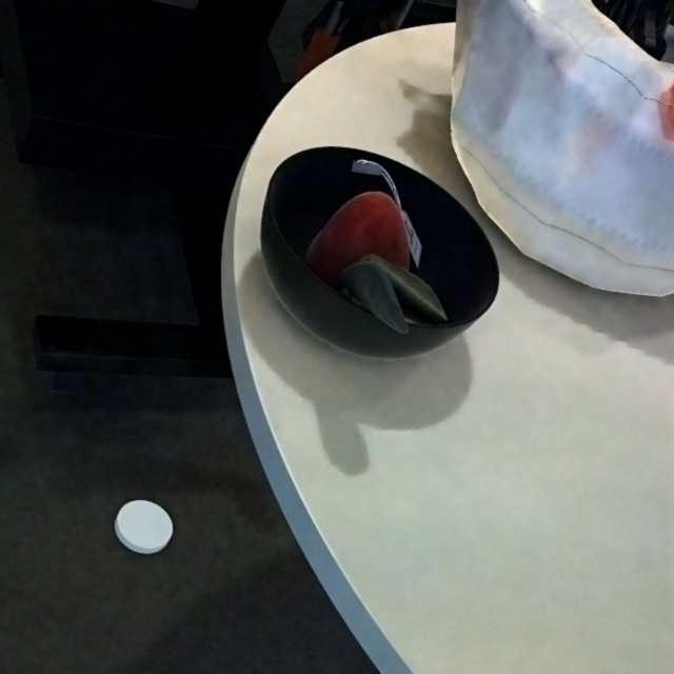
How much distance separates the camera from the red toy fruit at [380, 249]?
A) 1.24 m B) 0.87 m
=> B
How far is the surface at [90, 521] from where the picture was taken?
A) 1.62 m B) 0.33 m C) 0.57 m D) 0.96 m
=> A
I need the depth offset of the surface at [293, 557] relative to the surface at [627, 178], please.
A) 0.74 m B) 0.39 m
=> A
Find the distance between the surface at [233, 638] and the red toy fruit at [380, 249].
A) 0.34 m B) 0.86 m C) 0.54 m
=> B
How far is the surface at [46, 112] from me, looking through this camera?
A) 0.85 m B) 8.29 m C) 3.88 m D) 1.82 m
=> D
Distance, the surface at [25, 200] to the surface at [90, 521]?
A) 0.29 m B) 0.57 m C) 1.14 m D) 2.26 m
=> B
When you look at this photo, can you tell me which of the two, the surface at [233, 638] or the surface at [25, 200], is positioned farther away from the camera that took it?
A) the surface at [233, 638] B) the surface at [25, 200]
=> B
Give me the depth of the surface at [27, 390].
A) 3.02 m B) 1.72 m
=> B
